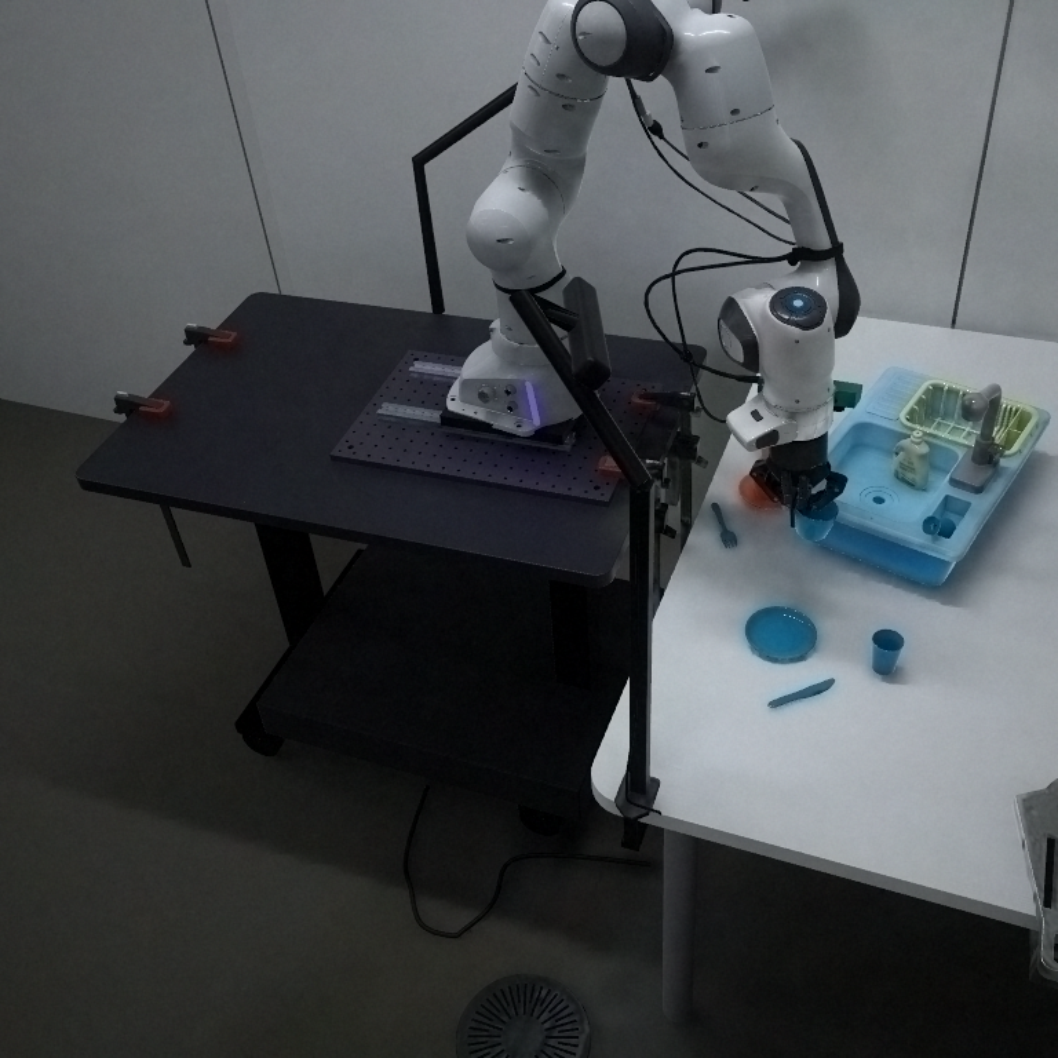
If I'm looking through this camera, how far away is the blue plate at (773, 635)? 1.65 metres
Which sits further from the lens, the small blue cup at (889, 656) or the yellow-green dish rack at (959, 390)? the yellow-green dish rack
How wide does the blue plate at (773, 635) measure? 0.10 metres
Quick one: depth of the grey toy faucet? 1.54 metres
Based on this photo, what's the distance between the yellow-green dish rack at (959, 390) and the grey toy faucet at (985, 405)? 0.35 metres
